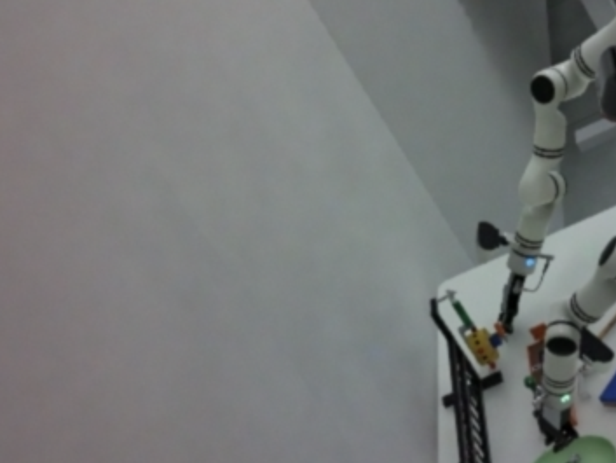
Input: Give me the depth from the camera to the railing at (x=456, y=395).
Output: 409 cm
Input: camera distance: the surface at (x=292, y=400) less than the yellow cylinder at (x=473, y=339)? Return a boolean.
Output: true
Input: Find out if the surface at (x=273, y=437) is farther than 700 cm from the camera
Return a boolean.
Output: false
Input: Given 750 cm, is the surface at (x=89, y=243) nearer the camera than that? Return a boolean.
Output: true
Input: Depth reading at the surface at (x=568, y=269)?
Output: 450 cm
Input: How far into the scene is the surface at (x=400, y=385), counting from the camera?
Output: 421 cm
